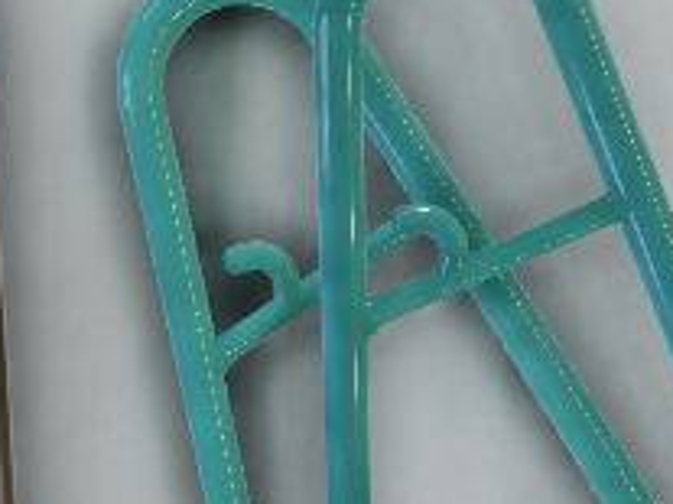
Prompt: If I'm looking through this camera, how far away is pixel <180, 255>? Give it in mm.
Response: about 215 mm

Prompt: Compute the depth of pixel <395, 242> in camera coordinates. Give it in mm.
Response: about 225 mm

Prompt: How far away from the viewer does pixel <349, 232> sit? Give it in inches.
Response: about 8.1 in

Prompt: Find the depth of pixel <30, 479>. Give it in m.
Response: about 0.224 m

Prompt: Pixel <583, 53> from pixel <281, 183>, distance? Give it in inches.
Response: about 2.4 in

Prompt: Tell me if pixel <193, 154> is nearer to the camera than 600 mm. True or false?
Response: true

